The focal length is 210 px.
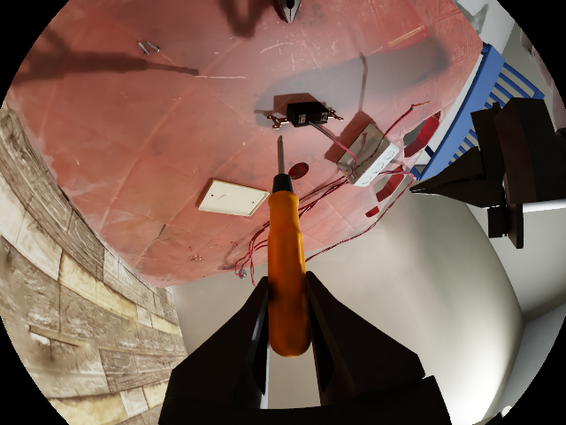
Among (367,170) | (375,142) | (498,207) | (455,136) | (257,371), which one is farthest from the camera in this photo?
(455,136)

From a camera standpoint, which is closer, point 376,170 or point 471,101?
point 376,170

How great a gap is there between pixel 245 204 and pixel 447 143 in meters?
1.599

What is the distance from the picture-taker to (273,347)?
0.085 metres

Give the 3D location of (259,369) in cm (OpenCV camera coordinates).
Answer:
(-1.1, 7.4, 7.8)

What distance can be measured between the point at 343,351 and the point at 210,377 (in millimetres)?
35

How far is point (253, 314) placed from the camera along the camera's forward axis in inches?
2.75

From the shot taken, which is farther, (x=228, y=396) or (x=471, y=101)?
(x=471, y=101)

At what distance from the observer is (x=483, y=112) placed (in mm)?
85

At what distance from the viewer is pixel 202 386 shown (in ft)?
0.114

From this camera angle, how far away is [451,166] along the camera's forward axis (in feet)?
0.387

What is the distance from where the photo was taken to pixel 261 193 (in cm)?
37.7

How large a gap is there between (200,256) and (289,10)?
51.4cm

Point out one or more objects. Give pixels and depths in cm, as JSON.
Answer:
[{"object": "blue bench", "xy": [446, 150], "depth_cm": 122.3}, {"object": "screwdriver", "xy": [281, 278], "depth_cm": 9.9}, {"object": "red twisted wire", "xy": [241, 274], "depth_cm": 70.0}, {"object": "cream cover plate", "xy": [234, 201], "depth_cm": 36.7}]

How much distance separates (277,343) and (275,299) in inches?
0.86

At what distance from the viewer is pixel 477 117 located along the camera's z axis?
0.090m

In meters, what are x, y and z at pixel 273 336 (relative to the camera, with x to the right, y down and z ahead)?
(-0.004, 0.060, 0.088)

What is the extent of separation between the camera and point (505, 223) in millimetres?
103
